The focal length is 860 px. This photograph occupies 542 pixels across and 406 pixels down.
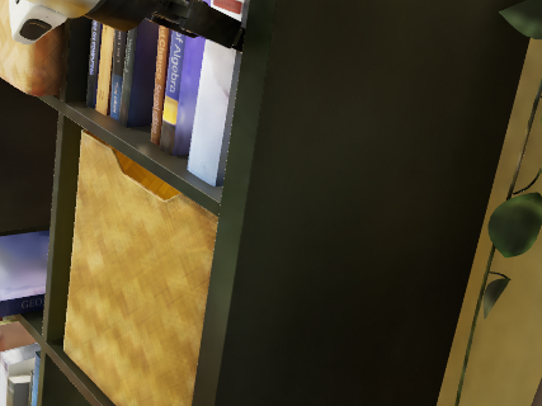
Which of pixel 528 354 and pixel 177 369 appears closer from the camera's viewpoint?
pixel 177 369

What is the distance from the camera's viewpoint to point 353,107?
860 millimetres

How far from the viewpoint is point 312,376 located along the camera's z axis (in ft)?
3.234

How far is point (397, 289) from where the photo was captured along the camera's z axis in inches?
40.48

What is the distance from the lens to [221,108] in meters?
0.859

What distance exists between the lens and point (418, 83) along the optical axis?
0.909m

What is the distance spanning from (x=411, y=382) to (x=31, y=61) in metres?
0.629

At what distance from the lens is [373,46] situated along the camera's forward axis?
0.845m

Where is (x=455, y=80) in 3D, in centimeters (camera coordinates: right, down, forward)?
(19.8, -13.3, 94.7)

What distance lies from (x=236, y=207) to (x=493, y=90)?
35.7cm

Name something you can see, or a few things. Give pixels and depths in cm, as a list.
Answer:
- dark grey book (116, 105): 103.3 cm

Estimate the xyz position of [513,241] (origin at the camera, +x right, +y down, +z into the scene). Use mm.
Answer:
(268, 42, 988)

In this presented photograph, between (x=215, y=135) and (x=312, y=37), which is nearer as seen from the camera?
(x=312, y=37)

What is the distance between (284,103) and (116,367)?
45.9 cm

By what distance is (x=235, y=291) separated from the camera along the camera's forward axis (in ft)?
2.792

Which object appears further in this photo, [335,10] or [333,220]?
[333,220]

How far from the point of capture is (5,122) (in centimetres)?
141.6

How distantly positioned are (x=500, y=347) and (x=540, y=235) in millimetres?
160
